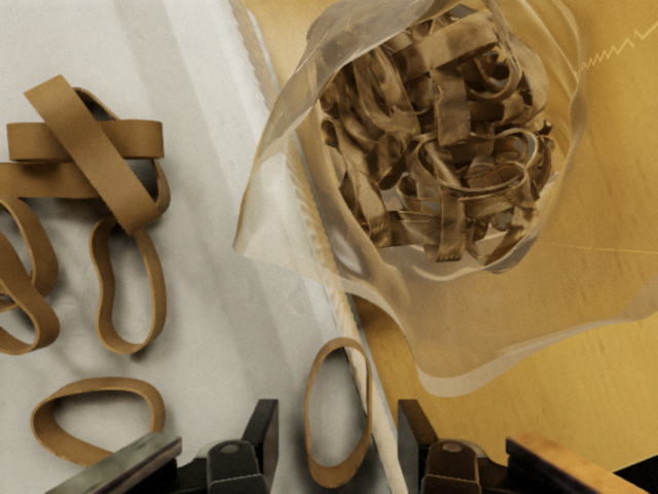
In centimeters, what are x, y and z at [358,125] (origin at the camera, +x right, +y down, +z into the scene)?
(1.3, -5.4, 19.7)

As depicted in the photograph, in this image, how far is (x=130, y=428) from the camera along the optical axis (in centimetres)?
18.2

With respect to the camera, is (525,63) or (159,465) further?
(525,63)

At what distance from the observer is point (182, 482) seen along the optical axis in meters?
0.109

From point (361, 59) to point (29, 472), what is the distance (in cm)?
21.4

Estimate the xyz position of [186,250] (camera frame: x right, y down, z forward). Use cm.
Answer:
(-5.8, 0.1, 18.1)

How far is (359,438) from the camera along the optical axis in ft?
0.573

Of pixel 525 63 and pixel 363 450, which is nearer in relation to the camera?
pixel 363 450

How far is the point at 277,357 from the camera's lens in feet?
0.576

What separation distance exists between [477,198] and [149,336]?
14.1 centimetres

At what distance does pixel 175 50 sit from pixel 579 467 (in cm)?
18.6

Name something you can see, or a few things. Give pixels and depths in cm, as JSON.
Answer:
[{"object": "brown rubber bands", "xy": [49, 276], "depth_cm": 16.5}, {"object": "rubber band", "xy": [103, 263], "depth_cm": 17.5}]

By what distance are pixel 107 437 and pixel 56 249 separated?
8.0cm

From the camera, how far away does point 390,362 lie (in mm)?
336

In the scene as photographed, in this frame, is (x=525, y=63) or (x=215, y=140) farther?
(x=525, y=63)

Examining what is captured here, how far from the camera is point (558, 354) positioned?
0.335 meters

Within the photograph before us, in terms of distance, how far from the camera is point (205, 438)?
0.182 meters

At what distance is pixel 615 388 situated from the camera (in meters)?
0.335
